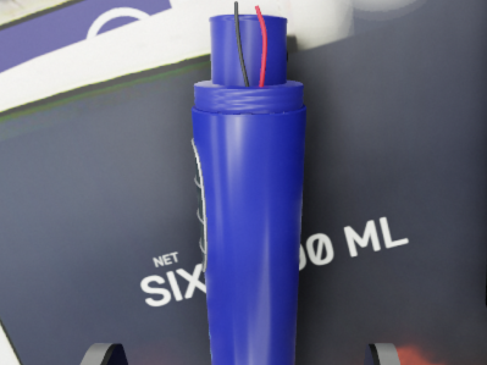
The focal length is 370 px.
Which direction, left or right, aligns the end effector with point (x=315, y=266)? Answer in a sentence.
To bring the tool in line with point (x=315, y=266), nudge it right.
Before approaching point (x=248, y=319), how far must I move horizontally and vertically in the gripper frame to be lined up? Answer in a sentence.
In the gripper frame, pointing the fingers straight at point (x=248, y=319) calls for a shift of 2 mm left and 11 mm down.
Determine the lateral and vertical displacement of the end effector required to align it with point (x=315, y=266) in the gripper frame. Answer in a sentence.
The sideways and vertical offset from the gripper's axis to point (x=315, y=266) is 24 mm right and 23 mm down.
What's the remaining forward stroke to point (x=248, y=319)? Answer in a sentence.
The fingertips would draw level with point (x=248, y=319) after a forward move of 23 mm.
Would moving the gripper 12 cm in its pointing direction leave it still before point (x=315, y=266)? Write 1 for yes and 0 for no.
0
